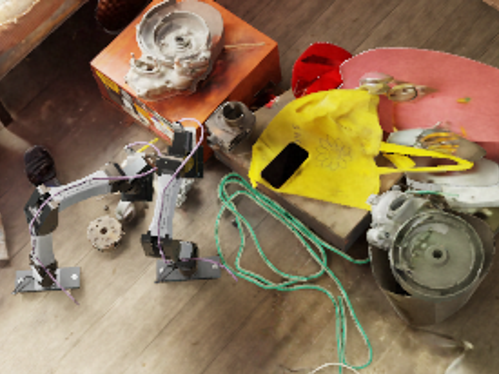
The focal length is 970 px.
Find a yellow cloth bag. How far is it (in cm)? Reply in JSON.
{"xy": [320, 124], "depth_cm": 319.8}
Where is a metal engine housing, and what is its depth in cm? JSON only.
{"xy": [173, 66], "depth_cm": 318.4}
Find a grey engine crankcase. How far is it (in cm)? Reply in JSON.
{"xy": [447, 253], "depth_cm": 305.7}
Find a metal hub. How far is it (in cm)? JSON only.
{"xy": [104, 227], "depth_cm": 323.4}
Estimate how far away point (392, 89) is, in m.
3.198
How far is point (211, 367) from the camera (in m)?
3.101
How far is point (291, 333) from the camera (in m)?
3.150
